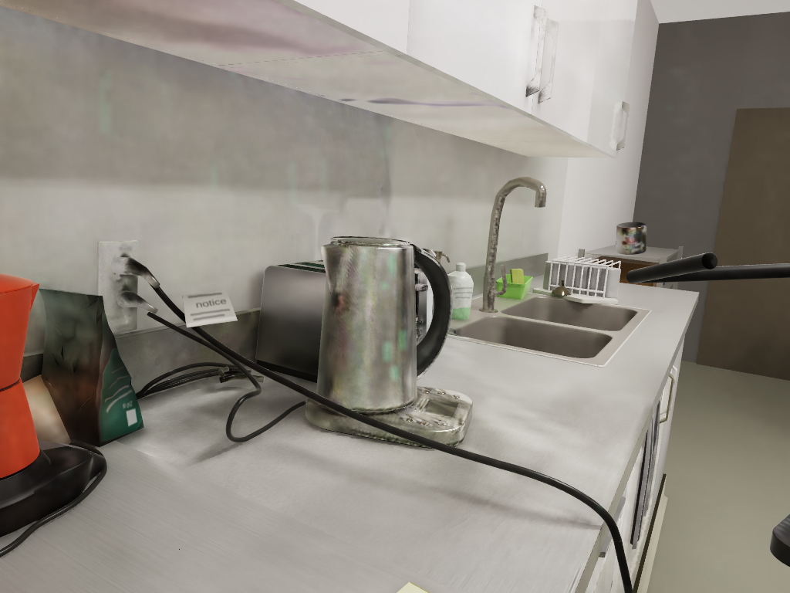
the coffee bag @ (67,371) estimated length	19.4 cm
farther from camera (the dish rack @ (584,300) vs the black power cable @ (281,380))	the dish rack
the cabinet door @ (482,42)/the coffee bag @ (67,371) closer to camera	the coffee bag
